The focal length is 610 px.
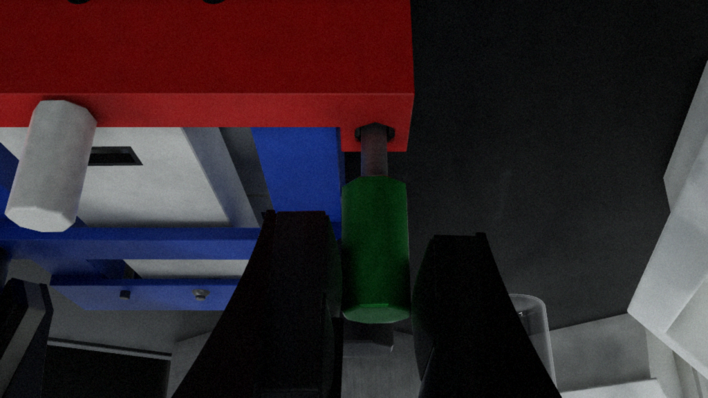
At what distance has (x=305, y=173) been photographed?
0.553 feet

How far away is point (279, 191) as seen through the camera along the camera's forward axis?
7.01 inches

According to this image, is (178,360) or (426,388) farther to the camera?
(178,360)

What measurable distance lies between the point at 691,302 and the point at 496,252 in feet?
0.38

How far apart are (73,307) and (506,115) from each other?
349 mm

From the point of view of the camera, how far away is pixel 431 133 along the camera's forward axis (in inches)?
8.89

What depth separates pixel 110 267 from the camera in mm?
253

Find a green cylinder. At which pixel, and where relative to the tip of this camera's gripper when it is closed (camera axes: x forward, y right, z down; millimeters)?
[374,202], offset (-3, -1, -10)

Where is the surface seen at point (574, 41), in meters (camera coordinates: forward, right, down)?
(0.180, 0.065, -0.046)

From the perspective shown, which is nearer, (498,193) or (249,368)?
(249,368)

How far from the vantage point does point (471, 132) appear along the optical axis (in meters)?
0.23

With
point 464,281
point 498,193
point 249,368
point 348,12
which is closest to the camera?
point 249,368

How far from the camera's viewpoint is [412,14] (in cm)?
17.0

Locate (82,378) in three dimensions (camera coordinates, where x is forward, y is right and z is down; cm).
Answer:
(99.2, -44.0, 29.2)

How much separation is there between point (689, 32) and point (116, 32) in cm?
15.5

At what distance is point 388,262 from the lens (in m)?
0.12

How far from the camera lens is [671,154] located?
23.9 centimetres

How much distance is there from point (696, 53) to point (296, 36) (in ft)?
0.42
